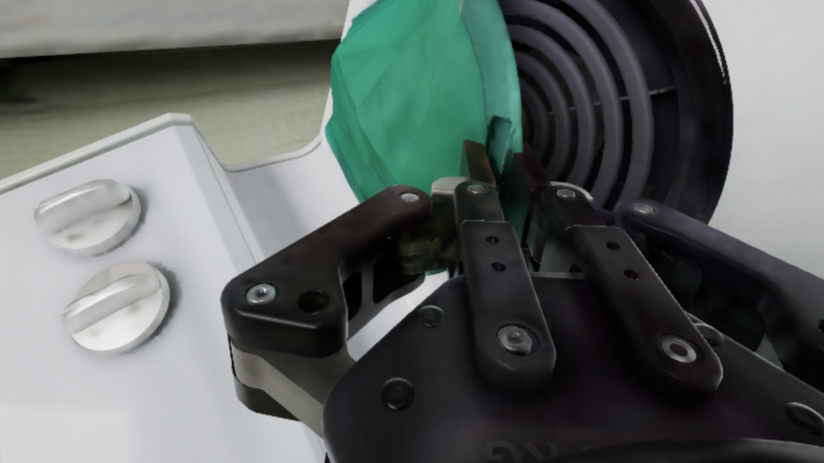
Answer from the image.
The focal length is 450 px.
on the wrist cam picture how far up or down is the stove knob at [135, 294] from where the fingers aim
[inches]
Down 3.3 inches.

Does reaching the stove knob at [135, 294] mean moving the hand left or right?
Left.

How far into the scene is the stove knob at [135, 294], counting from the camera? [inches]
About 8.9 inches.

